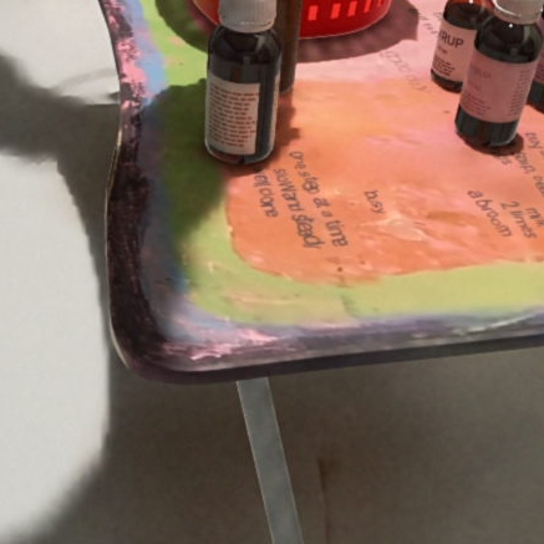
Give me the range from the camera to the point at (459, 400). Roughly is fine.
0.78 m.
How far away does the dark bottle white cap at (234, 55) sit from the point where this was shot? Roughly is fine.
0.51 m.
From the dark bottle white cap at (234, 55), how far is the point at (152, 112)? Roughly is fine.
0.11 m.
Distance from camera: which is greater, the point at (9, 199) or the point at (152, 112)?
The point at (9, 199).
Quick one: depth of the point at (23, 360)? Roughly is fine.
0.76 m.
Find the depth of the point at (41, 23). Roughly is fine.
1.24 m.
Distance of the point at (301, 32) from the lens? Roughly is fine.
0.68 m.
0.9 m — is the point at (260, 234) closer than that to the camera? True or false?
True.
